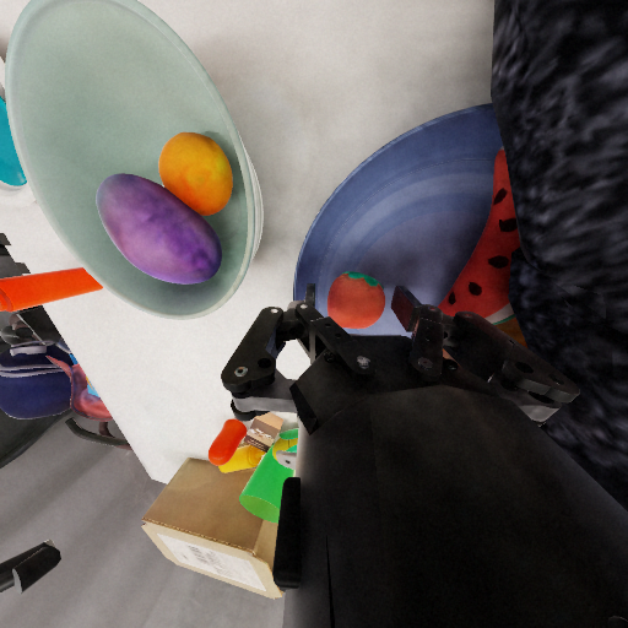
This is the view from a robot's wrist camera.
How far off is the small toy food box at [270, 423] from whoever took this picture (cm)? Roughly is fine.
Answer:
The camera is 30 centimeters from the small toy food box at [270, 423].
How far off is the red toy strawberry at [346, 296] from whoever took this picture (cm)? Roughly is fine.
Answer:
The camera is 15 centimeters from the red toy strawberry at [346, 296].
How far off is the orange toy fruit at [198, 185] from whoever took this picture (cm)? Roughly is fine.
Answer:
The camera is 14 centimeters from the orange toy fruit at [198, 185].
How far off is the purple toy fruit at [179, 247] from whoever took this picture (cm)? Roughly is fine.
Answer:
The camera is 14 centimeters from the purple toy fruit at [179, 247].
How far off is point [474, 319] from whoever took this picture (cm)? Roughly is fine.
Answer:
The camera is 11 centimeters from point [474, 319].
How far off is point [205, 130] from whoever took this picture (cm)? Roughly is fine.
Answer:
The camera is 15 centimeters from point [205, 130].
